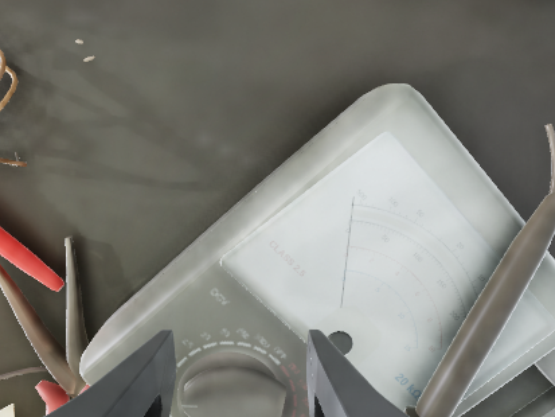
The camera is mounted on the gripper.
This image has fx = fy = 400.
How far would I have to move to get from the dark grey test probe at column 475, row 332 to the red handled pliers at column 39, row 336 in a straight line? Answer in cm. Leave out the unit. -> 17.1
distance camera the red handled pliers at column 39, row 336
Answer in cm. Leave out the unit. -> 17.2
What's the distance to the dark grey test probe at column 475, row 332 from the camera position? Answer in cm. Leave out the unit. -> 12.6
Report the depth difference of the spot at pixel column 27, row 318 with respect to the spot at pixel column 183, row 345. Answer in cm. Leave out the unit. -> 3.3
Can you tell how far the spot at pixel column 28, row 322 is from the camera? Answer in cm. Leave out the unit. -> 17.1
